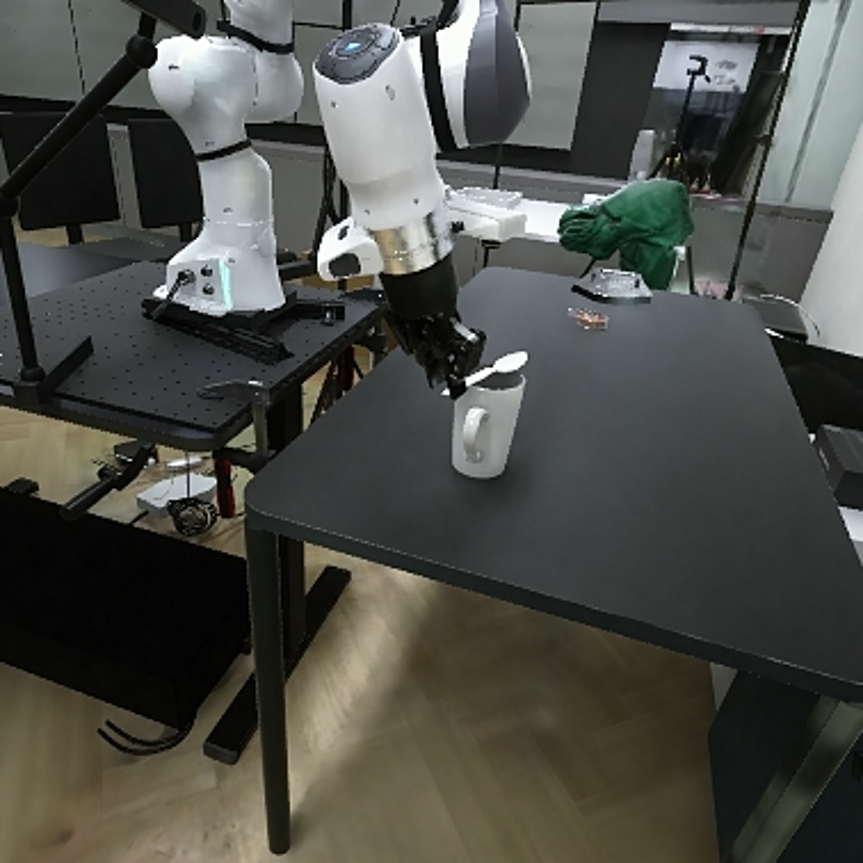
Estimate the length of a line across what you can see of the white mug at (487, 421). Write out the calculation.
Physical size ≈ 7.4 cm
Endpoints: (454, 413), (513, 428)
Apparent size = sqrt((513 - 454)^2 + (428 - 413)^2) = 61 px
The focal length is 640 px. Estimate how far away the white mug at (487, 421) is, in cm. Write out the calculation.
Depth = focal length * physical size / apparent size = 640 * 7.4 / 61 = 77.6 cm
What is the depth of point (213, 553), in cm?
155.3
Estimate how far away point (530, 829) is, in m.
1.191
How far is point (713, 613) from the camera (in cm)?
63.2
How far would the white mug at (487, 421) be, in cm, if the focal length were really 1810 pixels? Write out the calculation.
Depth = focal length * physical size / apparent size = 1810 * 7.4 / 61 = 219.6 cm
